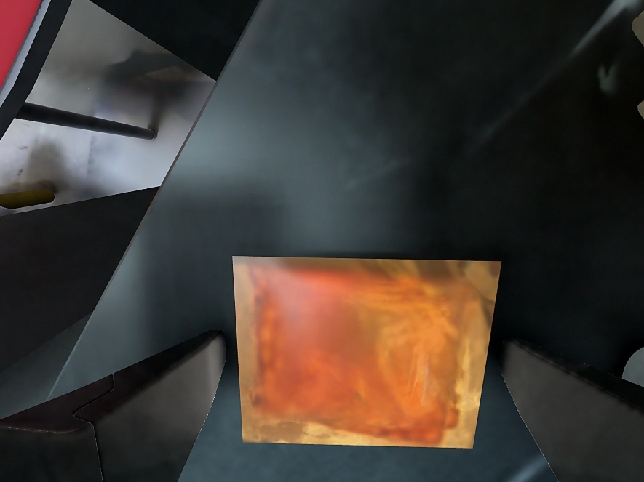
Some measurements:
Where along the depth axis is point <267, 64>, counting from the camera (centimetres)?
Point <267, 64> sits about 9.1 cm away.
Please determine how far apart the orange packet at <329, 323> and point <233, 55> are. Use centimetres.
My estimate is 7.3 cm.
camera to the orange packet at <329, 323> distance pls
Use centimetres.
Close to 9.9 cm.
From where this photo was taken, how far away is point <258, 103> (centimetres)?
Approximately 9.3 cm.
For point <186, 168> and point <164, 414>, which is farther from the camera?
Farther: point <186, 168>
